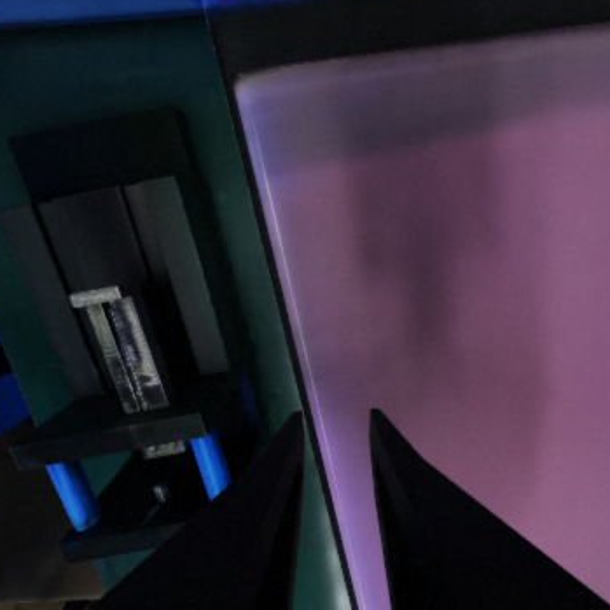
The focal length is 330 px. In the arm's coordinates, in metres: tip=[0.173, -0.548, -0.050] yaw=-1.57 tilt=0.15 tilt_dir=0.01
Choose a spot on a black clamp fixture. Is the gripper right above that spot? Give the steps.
Black clamp fixture: pixel (145, 367)
Where the gripper would land: (336, 395)
Offset right in the image ≈ -0.100 m
Offset up in the image ≈ -0.009 m, ignoring height (the point only appears above the landing spot because of the viewpoint)
Image right, in the arm's axes = (cos(yaw), sin(yaw)) = (cos(-1.57), sin(-1.57)) = (0.001, -1.000)
Image up, in the arm's axes = (-sin(yaw), cos(yaw)) = (1.000, 0.001)
Move = offset right · image right + offset up · image up = -0.100 · (0.001, -1.000) + (-0.009) · (1.000, 0.001) = (-0.009, 0.100) m
Goal = tip + move = (0.173, -0.548) + (-0.009, 0.100) = (0.164, -0.448) m
Distance to move = √((-0.009)² + 0.100²) = 0.100 m
Lined up (within 0.02 m)? 0.100 ≥ 0.02, so no
